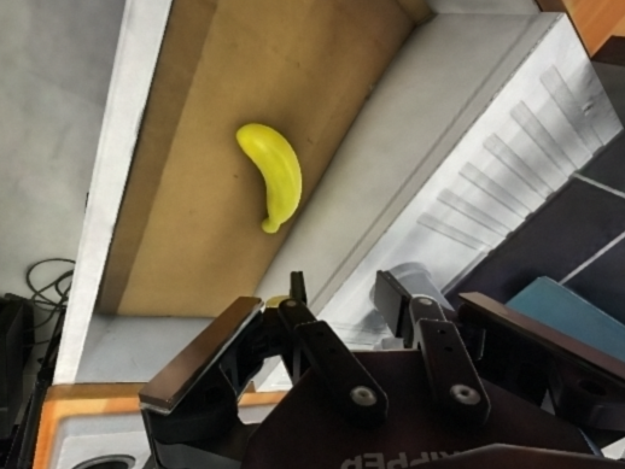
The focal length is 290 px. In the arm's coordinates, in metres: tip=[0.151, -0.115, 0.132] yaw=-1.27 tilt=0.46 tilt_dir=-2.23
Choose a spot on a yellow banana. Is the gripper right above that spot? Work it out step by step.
Yellow banana: pixel (258, 141)
Spot straight below the gripper: (293, 207)
Error right in the image: about -0.025 m
Error up in the image: about 0.055 m
Image right, in the arm's axes = (cos(yaw), sin(yaw)) = (cos(-1.27), sin(-1.27)) = (0.296, -0.955)
Image up, in the arm's axes = (-sin(yaw), cos(yaw)) = (0.955, 0.296)
Move = error right * image right + error up * image up = -0.025 * (0.296, -0.955) + 0.055 * (0.955, 0.296) = (0.045, 0.040) m
Target = tip + move = (0.151, -0.115) + (0.045, 0.040) = (0.196, -0.075) m
Length of the move = sqrt(0.045^2 + 0.040^2) = 0.060 m
Lined up (within 0.02 m)? 0.060 >= 0.02, so no
